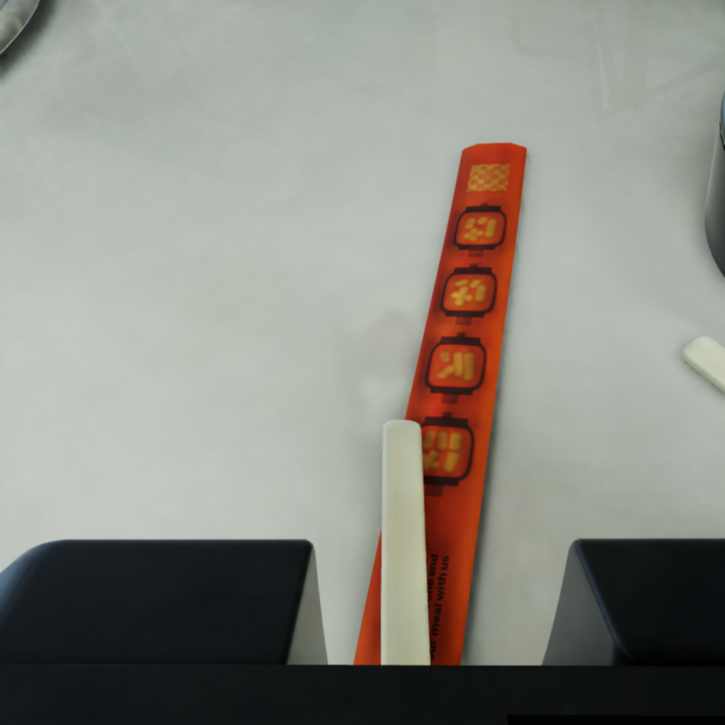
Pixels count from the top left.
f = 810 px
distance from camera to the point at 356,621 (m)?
around 0.186m
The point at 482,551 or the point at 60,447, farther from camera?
the point at 60,447
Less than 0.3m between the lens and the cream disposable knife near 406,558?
yes
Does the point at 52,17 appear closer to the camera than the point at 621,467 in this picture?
no
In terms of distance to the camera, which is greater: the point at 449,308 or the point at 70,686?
the point at 449,308
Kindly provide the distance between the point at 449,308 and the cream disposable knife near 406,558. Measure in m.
around 0.085m
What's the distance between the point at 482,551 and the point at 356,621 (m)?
around 0.034m
